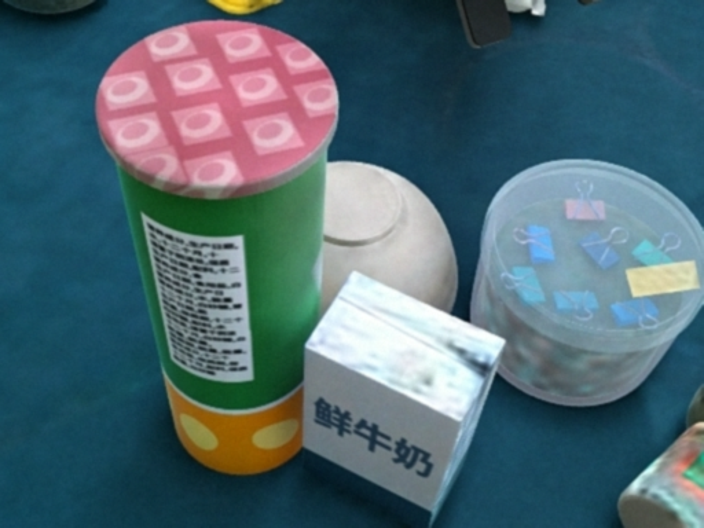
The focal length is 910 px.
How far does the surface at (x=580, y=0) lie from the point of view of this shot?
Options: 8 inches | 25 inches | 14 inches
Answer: 14 inches
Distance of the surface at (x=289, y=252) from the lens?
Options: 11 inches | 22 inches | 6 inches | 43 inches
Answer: 11 inches
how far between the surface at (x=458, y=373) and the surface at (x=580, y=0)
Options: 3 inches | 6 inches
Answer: 6 inches
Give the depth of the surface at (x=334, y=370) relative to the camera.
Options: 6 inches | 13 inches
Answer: 13 inches
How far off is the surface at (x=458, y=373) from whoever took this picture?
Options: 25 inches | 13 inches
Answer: 13 inches
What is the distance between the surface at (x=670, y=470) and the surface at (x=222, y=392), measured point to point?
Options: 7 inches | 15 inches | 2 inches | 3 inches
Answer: 7 inches
